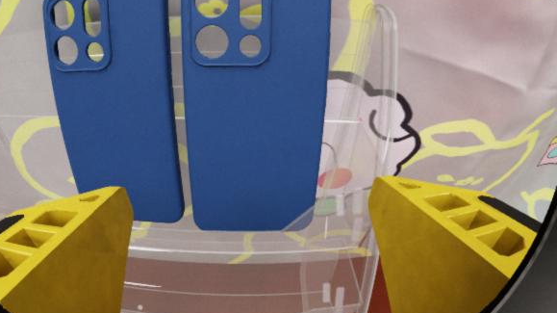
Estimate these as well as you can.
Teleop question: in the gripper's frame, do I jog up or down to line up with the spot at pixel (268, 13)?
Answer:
Up.
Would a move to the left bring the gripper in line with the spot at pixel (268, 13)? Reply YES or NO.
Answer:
NO.
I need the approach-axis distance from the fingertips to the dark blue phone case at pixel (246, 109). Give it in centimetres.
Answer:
6.5 centimetres.
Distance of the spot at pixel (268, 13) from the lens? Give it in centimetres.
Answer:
14.0 centimetres.
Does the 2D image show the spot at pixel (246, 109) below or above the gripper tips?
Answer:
Above.
